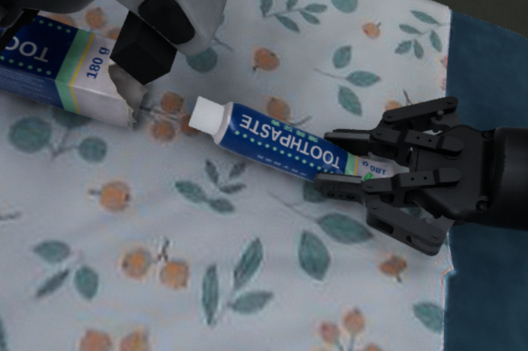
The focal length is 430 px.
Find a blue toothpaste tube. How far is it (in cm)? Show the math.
Pixel: (262, 136)
Opposite edges: (295, 175), (312, 133)
Span in the image = √((312 - 295)² + (175 - 133)²) = 45 px
Real span ≈ 3.7 cm
Distance = focal length × real span / span in the image = 430 × 3.7 / 45 = 35.4 cm
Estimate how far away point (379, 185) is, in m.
0.331
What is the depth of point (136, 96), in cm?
35.3
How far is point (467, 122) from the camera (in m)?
0.442
